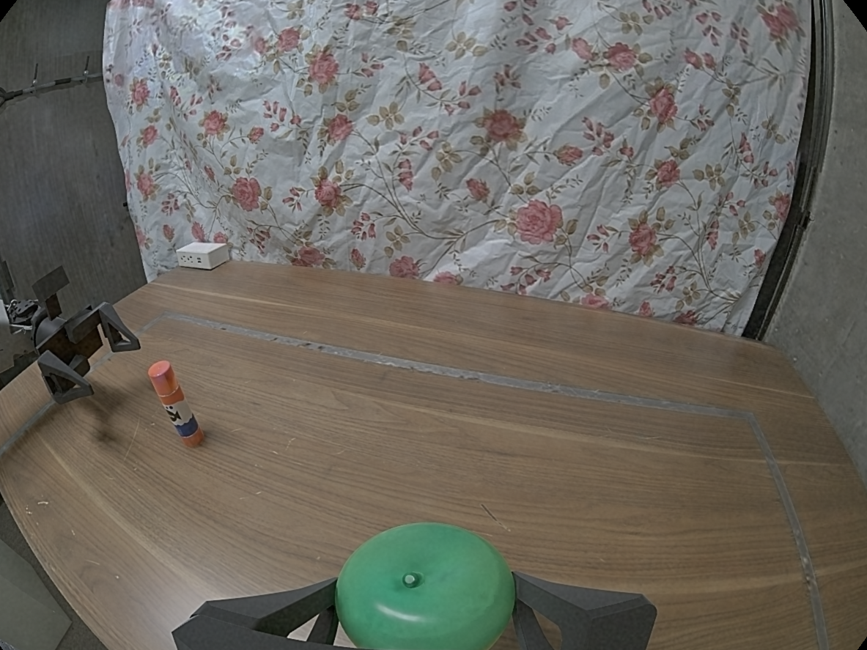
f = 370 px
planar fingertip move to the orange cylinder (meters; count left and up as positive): 0.258, 0.081
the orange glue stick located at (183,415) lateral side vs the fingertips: left
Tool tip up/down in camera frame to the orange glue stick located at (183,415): up
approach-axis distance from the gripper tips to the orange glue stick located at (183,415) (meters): 0.189
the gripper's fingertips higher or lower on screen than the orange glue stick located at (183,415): lower
